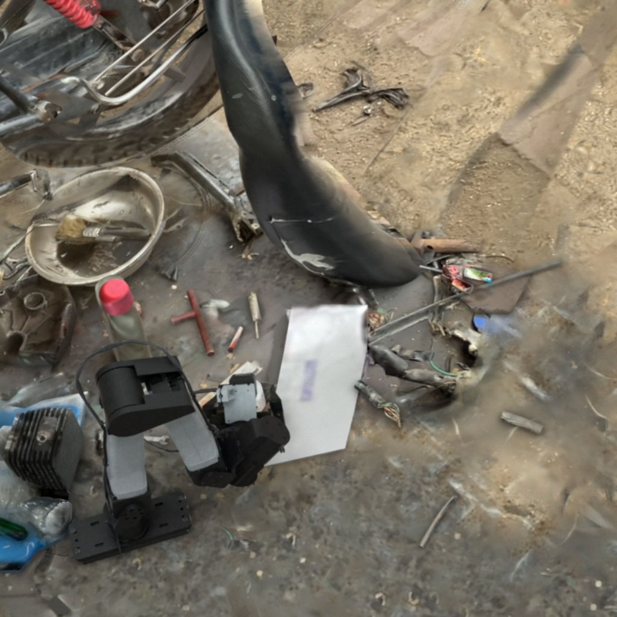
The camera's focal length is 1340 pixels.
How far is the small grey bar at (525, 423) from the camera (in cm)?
225.4
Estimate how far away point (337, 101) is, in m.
2.740
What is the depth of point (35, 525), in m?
2.233
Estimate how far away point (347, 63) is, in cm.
278.6
